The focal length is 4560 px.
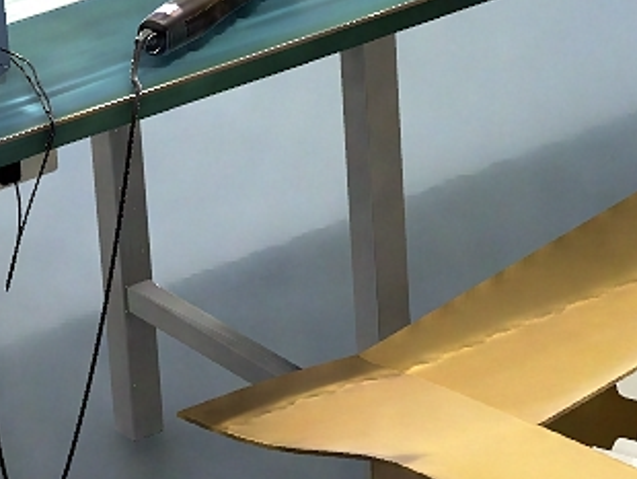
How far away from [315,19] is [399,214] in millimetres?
430

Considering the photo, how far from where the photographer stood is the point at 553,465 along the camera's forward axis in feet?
12.945

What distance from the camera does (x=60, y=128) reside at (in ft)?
12.561

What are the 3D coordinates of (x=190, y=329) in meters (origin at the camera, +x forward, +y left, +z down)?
(4.721, 0.133, 0.094)

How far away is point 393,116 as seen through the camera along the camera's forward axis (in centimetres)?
433.0

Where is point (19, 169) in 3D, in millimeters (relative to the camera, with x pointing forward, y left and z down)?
(3895, 256, -60)

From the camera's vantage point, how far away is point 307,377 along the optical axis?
4129 mm

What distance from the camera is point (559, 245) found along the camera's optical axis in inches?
171.25

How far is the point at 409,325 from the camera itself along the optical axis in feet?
13.850

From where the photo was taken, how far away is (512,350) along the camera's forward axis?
13.683 feet

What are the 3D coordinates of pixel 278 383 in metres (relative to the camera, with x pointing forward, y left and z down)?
(4.116, 0.036, 0.130)

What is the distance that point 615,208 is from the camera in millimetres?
4413

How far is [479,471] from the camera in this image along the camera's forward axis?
3916 millimetres
